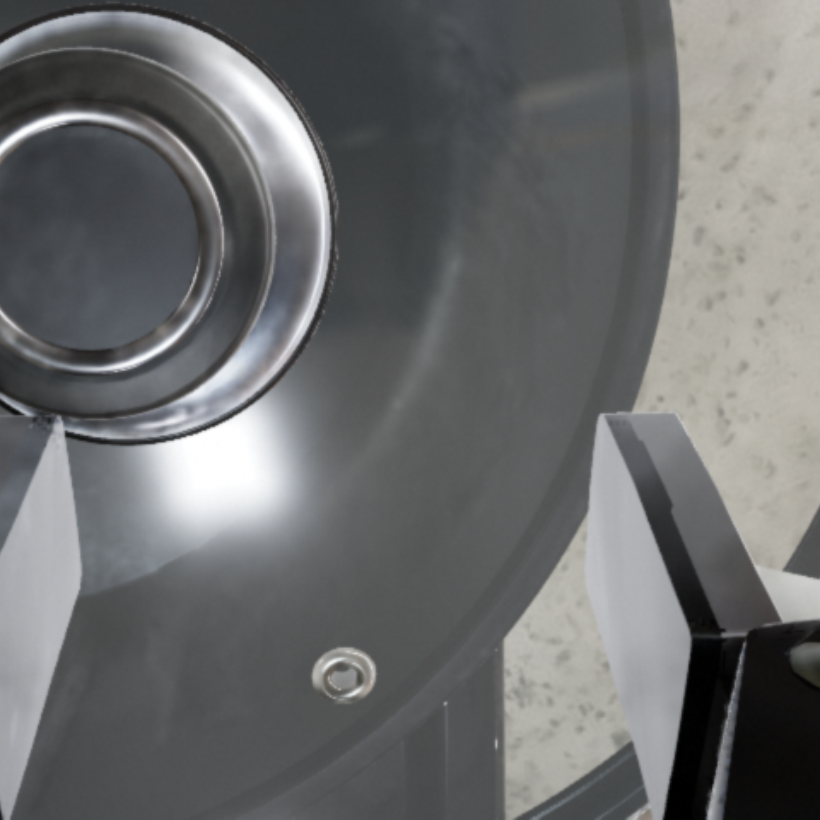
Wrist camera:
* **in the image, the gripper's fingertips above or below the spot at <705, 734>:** above
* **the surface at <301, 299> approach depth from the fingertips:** 5 cm
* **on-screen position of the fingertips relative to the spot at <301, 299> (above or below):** below
